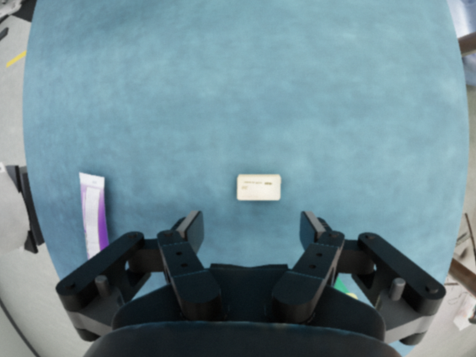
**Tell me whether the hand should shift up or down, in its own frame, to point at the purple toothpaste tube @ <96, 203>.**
down

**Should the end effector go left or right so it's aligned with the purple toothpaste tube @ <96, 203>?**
left

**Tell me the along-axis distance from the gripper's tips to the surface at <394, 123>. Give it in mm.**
about 87 mm

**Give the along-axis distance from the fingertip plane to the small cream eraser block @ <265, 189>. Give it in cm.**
about 7.6 cm

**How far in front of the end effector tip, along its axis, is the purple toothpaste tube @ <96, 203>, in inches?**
about 2.9 in

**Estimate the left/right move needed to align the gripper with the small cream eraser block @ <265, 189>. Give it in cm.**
1.3 cm right

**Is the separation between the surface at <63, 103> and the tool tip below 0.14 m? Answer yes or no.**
no

